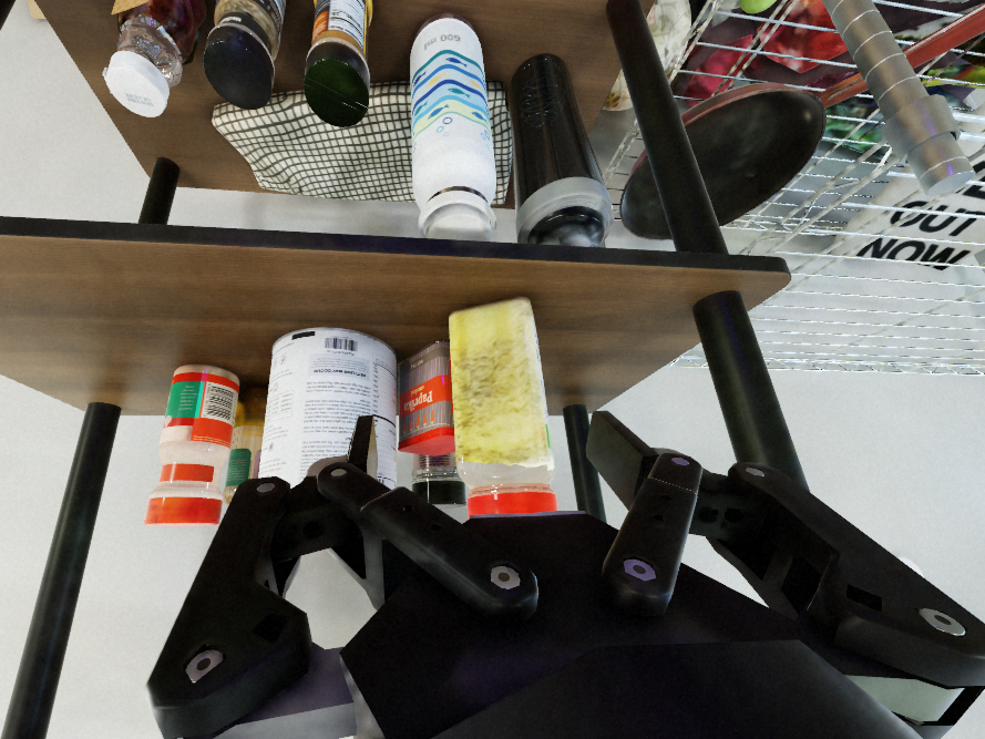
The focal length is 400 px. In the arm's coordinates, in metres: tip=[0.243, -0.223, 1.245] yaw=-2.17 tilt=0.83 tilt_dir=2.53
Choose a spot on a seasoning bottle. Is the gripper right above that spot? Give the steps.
Seasoning bottle: at (490, 457)
Spot straight below the gripper: above the image
Gap right in the image ≈ 0.016 m
Gap up in the image ≈ -0.063 m
Image right, in the arm's axes = (cos(yaw), sin(yaw)) = (cos(-2.17), sin(-2.17)) = (-0.564, -0.826)
Image up, in the arm's axes = (-sin(yaw), cos(yaw)) = (0.826, -0.564)
Move = gap right * image right + gap up * image up = 0.016 * (-0.564, -0.826) + (-0.063) * (0.826, -0.564) = (-0.061, 0.022) m
Goal = tip + move = (0.243, -0.223) + (-0.061, 0.022) = (0.182, -0.201) m
Length of the move = sqrt((-0.061)^2 + 0.022^2) = 0.065 m
Lined up (within 0.02 m)? 0.065 >= 0.02, so no
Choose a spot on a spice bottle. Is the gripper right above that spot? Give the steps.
Spice bottle: at (339, 9)
Spot straight below the gripper: above the image
Gap right in the image ≈ -0.086 m
Gap up in the image ≈ -0.046 m
Image right, in the arm's axes = (cos(yaw), sin(yaw)) = (cos(-2.17), sin(-2.17)) = (-0.564, -0.826)
Image up, in the arm's axes = (-sin(yaw), cos(yaw)) = (0.826, -0.564)
Move = gap right * image right + gap up * image up = -0.086 * (-0.564, -0.826) + (-0.046) * (0.826, -0.564) = (0.011, 0.097) m
Goal = tip + move = (0.243, -0.223) + (0.011, 0.097) = (0.254, -0.126) m
Length of the move = sqrt(0.011^2 + 0.097^2) = 0.098 m
Lined up (within 0.02 m)? 0.098 >= 0.02, so no
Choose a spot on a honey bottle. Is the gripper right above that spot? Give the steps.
Honey bottle: at (160, 20)
Spot straight below the gripper: above the image
Gap right in the image ≈ -0.235 m
Gap up in the image ≈ -0.051 m
Image right, in the arm's axes = (cos(yaw), sin(yaw)) = (cos(-2.17), sin(-2.17)) = (-0.564, -0.826)
Image up, in the arm's axes = (-sin(yaw), cos(yaw)) = (0.826, -0.564)
Move = gap right * image right + gap up * image up = -0.235 * (-0.564, -0.826) + (-0.051) * (0.826, -0.564) = (0.090, 0.223) m
Goal = tip + move = (0.243, -0.223) + (0.090, 0.223) = (0.333, 0.000) m
Length of the move = sqrt(0.090^2 + 0.223^2) = 0.240 m
Lined up (within 0.02 m)? 0.240 >= 0.02, so no
